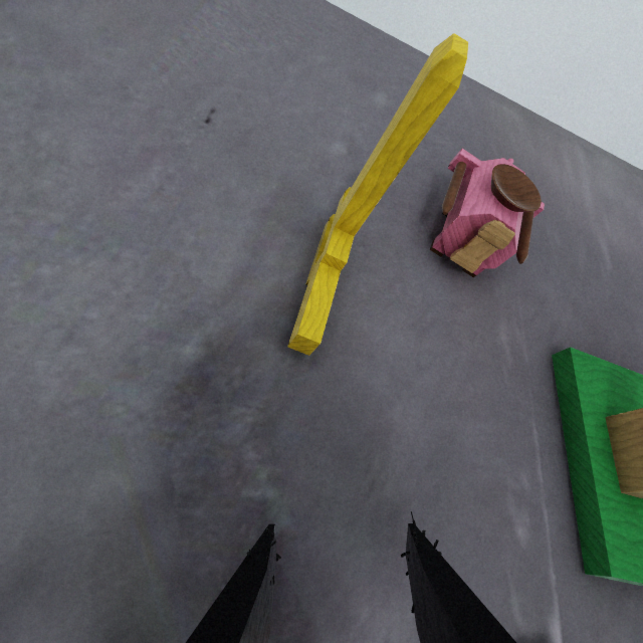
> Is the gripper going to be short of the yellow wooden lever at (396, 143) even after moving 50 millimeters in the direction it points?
Yes
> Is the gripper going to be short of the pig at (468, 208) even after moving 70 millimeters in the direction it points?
Yes
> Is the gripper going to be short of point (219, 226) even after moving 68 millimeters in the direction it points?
Yes
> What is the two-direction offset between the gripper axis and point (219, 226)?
To center point (219, 226) on the tool axis, the gripper moves 6.2 centimeters to the left and 6.4 centimeters up.
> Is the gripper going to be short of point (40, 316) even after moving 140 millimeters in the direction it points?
No
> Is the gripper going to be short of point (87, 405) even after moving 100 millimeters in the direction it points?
No
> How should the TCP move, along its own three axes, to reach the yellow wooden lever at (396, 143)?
The gripper should go 2.6 centimeters to the right, 10.3 centimeters up and 10.2 centimeters forward.
